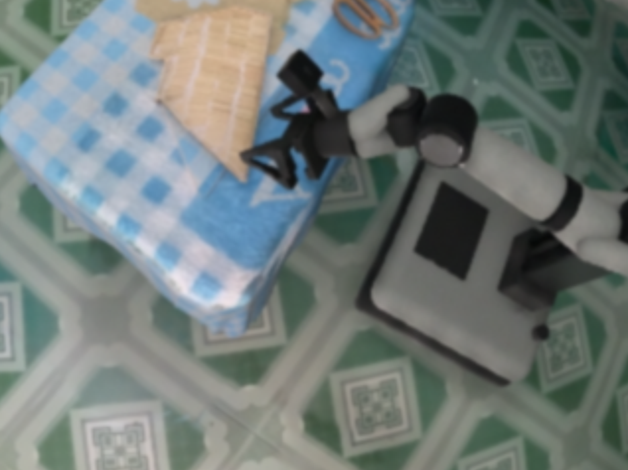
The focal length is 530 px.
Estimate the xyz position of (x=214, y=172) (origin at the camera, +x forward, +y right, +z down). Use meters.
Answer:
(0.751, -0.144, -0.090)

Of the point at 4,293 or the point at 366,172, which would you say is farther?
the point at 366,172

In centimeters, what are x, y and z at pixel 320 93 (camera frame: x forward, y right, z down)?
(58.1, 1.0, -15.7)

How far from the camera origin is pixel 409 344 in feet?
4.502

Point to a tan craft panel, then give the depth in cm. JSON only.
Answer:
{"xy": [214, 89], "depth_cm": 78.0}

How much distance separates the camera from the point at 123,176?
0.712 m

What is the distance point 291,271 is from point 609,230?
2.922ft

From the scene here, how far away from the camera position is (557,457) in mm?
1409

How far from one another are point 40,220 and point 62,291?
194 millimetres

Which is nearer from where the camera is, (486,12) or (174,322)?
(174,322)

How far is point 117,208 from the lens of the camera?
698 mm

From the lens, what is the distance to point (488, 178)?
554 mm

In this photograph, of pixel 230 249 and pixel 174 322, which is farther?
pixel 174 322

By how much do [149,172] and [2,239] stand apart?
2.279 feet

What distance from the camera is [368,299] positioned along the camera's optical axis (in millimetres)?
1244

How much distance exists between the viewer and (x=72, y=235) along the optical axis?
120.8 centimetres

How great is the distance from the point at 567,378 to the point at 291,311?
2.949ft

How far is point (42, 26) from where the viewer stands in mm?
1322
